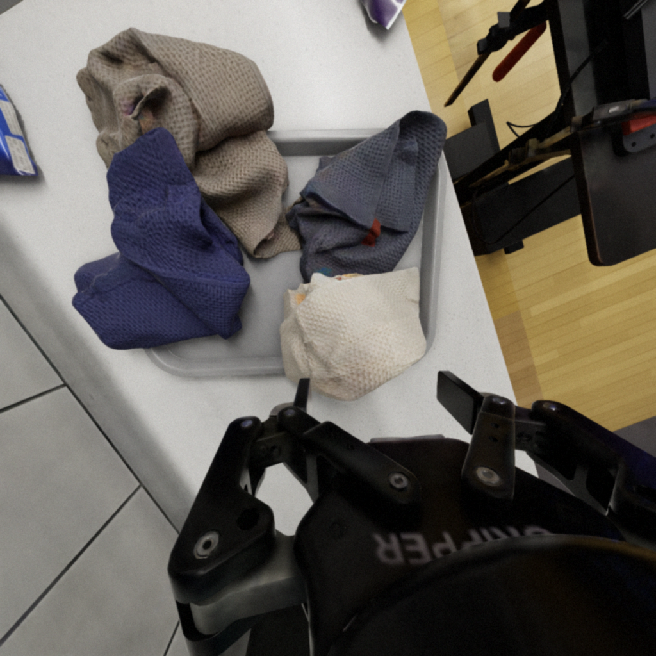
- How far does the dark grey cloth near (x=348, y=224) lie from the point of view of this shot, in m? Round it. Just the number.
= 0.27
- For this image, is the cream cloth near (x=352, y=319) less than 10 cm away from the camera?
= No.
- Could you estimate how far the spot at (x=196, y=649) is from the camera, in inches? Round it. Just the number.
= 2
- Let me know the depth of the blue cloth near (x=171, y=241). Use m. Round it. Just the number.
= 0.24
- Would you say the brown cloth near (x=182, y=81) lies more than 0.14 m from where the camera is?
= Yes.
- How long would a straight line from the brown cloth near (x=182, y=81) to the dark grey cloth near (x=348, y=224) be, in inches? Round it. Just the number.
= 8
